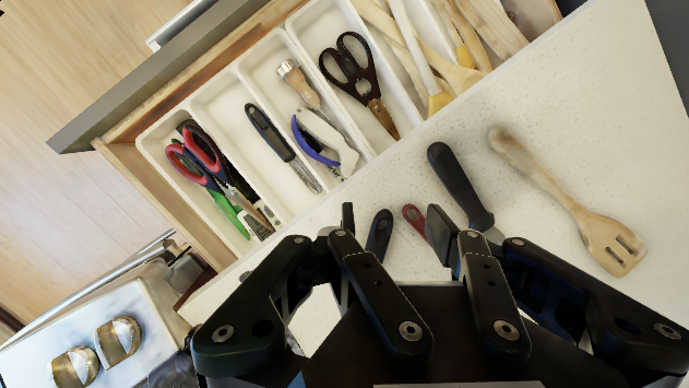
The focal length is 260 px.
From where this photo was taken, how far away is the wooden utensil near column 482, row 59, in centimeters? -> 40.9 cm
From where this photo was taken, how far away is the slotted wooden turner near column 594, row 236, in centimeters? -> 34.5 cm
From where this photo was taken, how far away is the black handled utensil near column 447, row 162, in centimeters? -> 29.6 cm
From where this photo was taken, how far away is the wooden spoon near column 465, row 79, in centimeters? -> 38.7 cm
